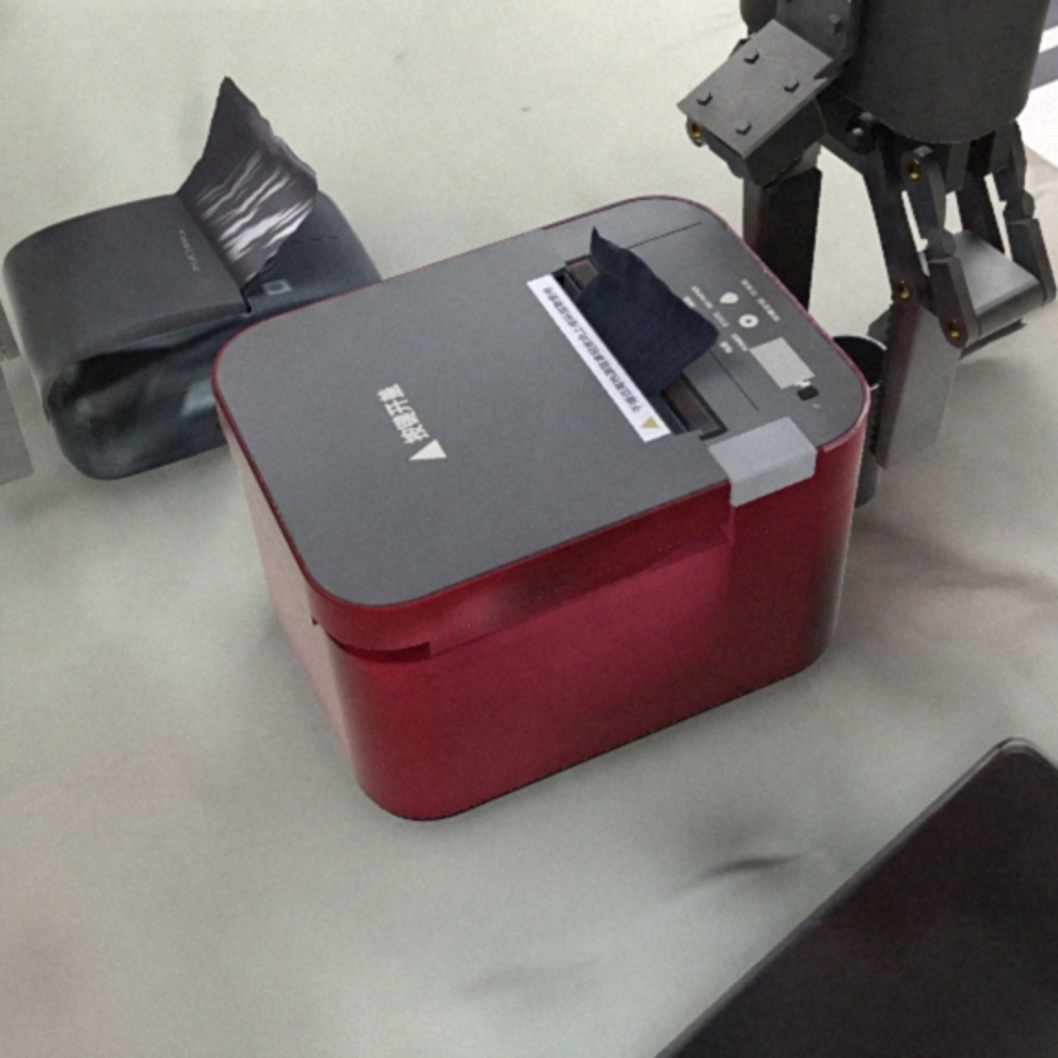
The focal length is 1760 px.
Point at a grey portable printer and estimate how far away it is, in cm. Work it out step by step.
Location: (166, 300)
Edges: (42, 407), (317, 186)
Span in pixels = √((317 − 42)² + (407 − 186)²) = 353 px
Physical span ≈ 11.8 cm
Depth = focal length × physical span ÷ span in pixels = 1760 × 11.8 ÷ 353 = 58.8 cm
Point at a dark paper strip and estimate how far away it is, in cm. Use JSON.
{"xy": [649, 322], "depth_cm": 48.7}
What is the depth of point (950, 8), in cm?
40.6
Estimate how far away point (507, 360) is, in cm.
49.0
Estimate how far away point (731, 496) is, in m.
0.457
